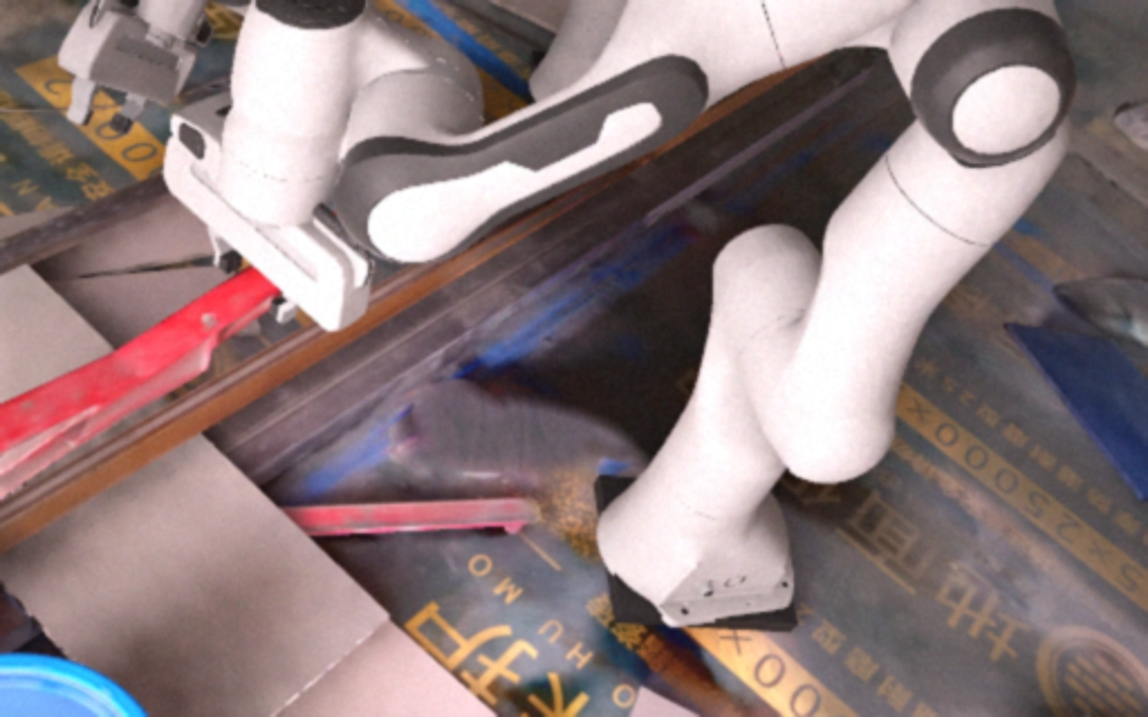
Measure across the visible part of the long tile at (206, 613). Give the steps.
Real size ≈ 23.8 cm
Edges: (112, 512), (291, 703)
Apparent size = √((291 - 112)² + (703 - 512)²) = 262 px
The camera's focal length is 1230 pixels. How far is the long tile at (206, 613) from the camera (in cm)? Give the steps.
Depth = focal length · real size / apparent size = 1230 · 23.8 / 262 = 111.7 cm
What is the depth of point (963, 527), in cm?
150.7
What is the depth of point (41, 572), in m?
1.04
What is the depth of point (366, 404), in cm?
130.3
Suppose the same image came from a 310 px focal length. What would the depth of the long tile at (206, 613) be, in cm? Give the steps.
Depth = focal length · real size / apparent size = 310 · 23.8 / 262 = 28.2 cm
